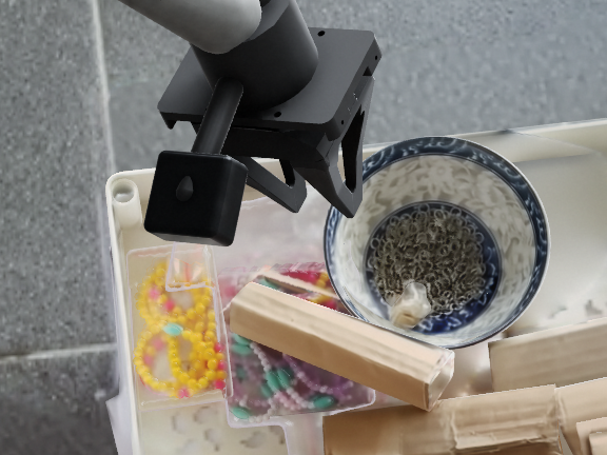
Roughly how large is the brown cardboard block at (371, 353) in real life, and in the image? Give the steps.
Physical size: about 12.0 cm
Edge pixels: (232, 298), (447, 384)
Apparent size = sqrt((447 - 232)^2 + (384 - 298)^2) = 232 px
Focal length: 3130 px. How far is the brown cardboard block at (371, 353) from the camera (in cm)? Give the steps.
Distance from the camera = focal length * physical size / apparent size = 3130 * 12.0 / 232 = 161.9 cm
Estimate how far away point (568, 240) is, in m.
1.70
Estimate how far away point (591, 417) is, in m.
1.61
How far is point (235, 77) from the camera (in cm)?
154.6
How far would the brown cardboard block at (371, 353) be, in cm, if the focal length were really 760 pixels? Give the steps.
Distance from the camera = focal length * physical size / apparent size = 760 * 12.0 / 232 = 39.3 cm
